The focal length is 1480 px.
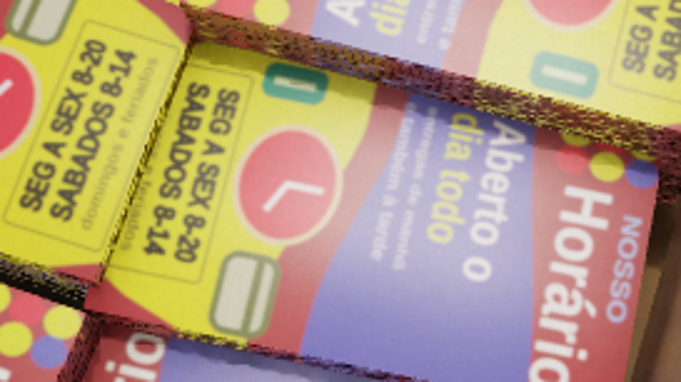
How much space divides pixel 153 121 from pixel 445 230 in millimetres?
53

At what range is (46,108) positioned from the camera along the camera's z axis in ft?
0.83

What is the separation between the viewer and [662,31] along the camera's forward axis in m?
0.24

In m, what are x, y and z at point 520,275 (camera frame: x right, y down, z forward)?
(0.030, 0.014, 0.247)

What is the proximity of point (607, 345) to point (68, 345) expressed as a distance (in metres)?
0.09

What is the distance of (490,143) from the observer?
25.4 cm

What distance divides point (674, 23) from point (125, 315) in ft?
0.34

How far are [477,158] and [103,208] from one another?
0.207ft

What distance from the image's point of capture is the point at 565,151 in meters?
0.25

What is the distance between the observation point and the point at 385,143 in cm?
25.4

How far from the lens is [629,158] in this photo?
0.828ft

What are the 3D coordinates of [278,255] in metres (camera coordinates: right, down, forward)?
(-0.010, 0.011, 0.250)

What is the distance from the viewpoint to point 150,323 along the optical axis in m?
0.25

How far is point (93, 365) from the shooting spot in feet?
0.84

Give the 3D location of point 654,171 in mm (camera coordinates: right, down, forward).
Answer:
(54, -3, 252)

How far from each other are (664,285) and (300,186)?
67 mm

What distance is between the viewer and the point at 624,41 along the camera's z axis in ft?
0.80
